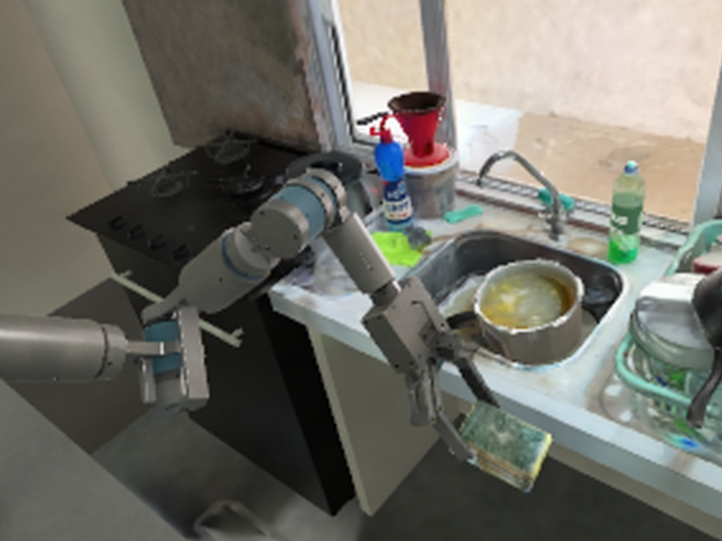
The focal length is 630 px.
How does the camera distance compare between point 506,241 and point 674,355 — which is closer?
point 674,355

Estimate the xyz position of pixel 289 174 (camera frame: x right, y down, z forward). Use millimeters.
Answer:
(-136, -188, 1273)

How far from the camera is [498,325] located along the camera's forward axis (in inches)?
49.67

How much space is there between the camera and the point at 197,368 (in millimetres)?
814

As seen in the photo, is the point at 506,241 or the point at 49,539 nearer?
the point at 49,539

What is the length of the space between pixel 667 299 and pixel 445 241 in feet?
1.912

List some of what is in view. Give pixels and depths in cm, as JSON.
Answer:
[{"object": "round metal pot", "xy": [521, 317], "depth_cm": 126.2}, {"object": "green detergent bottle", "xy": [628, 223], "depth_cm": 122.0}]

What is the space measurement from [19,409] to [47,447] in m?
0.048

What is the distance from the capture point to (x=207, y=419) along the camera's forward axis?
2.186 meters

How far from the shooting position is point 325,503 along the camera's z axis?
186.3cm

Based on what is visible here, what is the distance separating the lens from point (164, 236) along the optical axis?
1.636 meters

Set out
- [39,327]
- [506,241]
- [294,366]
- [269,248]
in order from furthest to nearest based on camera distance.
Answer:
[294,366], [506,241], [39,327], [269,248]

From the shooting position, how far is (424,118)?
4.672 feet

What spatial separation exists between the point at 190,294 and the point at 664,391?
674mm

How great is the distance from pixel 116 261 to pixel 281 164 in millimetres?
556

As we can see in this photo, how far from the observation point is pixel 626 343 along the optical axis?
38.60 inches

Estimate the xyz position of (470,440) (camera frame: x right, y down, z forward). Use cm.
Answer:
(13.7, 21.0, 76.6)

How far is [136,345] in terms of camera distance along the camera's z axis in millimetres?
798
